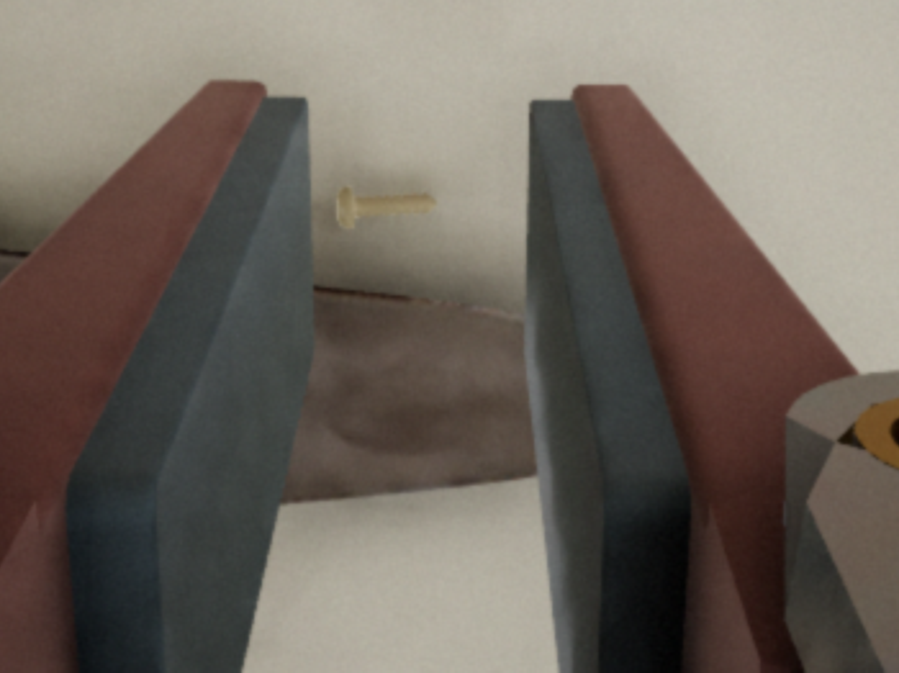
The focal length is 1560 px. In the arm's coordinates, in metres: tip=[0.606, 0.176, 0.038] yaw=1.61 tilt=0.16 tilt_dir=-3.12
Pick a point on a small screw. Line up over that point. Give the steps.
Small screw: pixel (384, 204)
Where the gripper would land: (427, 168)
Gap right in the picture: about -0.004 m
Gap up in the picture: about -0.003 m
Picture right, in the arm's axes = (cos(yaw), sin(yaw)) = (cos(1.61), sin(1.61)) = (-0.039, 0.999)
Picture up, in the arm's axes = (-sin(yaw), cos(yaw)) = (-0.999, -0.039)
Move = gap right * picture right + gap up * picture up = -0.004 * (-0.039, 0.999) + (-0.003) * (-0.999, -0.039) = (0.003, -0.004) m
New position = tip + move = (0.606, 0.176) + (0.003, -0.004) = (0.609, 0.172) m
Length of the move = sqrt(0.003^2 + (-0.004)^2) = 0.005 m
Lined up to begin with (within 0.02 m)? 0.005 < 0.02, so yes
